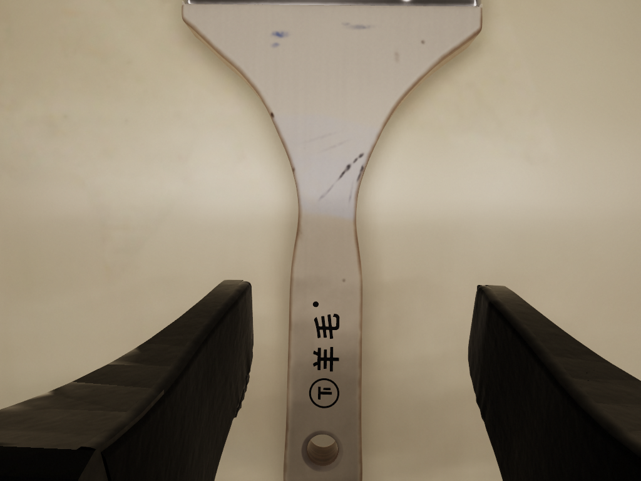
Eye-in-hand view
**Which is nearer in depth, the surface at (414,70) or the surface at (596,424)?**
surface at (596,424)

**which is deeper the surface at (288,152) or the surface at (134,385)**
surface at (288,152)

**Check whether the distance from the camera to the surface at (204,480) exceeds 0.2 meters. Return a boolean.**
False

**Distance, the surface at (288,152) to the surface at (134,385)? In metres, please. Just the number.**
0.096

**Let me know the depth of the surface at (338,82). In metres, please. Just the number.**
0.153

